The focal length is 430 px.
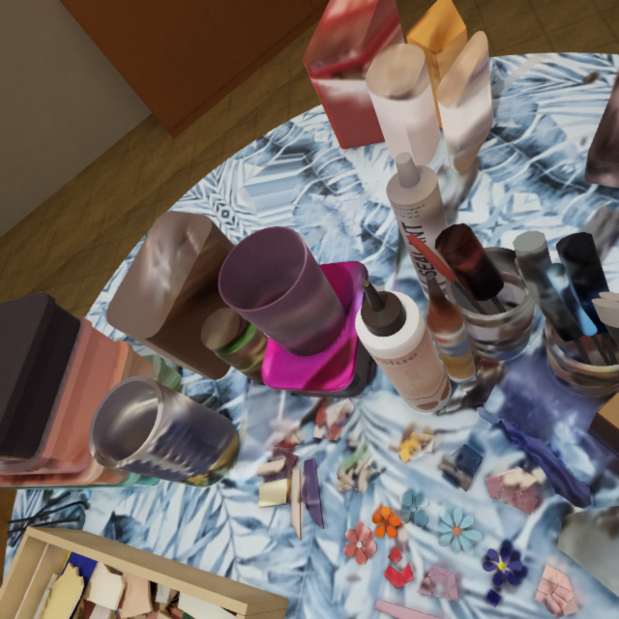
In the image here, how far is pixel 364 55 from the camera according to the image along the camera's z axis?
0.620 metres

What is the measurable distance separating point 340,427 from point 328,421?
1.8 cm

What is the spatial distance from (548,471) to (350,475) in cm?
20.3

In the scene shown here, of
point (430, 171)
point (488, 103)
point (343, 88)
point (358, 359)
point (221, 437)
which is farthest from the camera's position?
point (343, 88)

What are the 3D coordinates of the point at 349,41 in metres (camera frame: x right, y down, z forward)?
(0.058, -0.386, 0.621)

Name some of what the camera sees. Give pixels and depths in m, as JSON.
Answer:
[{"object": "grey-blue flower", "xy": [418, 520], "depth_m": 0.446}, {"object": "bottle", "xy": [456, 352], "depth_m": 0.424}, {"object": "purple cup", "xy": [303, 308], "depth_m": 0.423}, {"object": "dark plastic box", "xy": [17, 439], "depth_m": 0.428}]

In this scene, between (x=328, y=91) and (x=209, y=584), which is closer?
(x=209, y=584)

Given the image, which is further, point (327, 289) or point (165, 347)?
point (165, 347)

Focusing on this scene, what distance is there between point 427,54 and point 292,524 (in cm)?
63.7

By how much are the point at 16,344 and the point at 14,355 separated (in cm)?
1.3

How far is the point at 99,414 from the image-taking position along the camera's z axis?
48.7cm

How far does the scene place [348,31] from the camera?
0.634m

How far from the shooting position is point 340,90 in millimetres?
670

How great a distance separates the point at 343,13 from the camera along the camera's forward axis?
665 mm

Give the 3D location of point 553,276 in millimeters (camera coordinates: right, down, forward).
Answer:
(191, -26, 337)

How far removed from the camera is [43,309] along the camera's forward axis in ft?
1.548

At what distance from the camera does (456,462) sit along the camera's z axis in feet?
1.493

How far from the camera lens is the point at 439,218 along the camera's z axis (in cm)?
42.7
